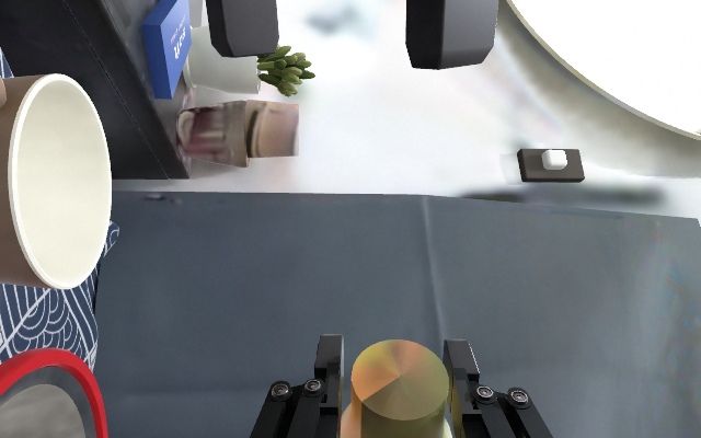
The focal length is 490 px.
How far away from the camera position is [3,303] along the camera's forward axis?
29.8 centimetres

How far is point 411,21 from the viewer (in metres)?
0.09

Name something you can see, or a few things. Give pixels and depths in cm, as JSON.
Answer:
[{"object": "blue box", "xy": [169, 47], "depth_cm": 36.9}, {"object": "brownish-pink cup", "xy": [213, 142], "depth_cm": 45.2}, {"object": "pinkish cup", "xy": [263, 123], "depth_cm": 46.1}]

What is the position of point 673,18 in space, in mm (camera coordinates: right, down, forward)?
(394, -246, 598)

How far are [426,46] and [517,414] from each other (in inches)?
4.27

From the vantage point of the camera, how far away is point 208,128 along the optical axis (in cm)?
45.0

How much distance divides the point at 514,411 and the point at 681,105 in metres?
0.55

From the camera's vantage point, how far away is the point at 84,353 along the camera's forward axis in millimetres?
395

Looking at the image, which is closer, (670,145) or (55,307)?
(55,307)

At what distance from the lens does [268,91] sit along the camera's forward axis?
557 millimetres

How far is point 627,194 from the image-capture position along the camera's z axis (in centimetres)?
56.0

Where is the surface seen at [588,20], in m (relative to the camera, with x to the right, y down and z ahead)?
(0.283, -0.236, 0.581)

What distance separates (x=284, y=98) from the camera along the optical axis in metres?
0.56

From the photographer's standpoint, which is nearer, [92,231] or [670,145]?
[92,231]

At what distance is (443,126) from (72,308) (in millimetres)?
413

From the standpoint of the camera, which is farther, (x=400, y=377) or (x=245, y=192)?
(x=245, y=192)

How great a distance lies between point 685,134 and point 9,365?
0.63 meters

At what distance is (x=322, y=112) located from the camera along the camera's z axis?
1.820ft
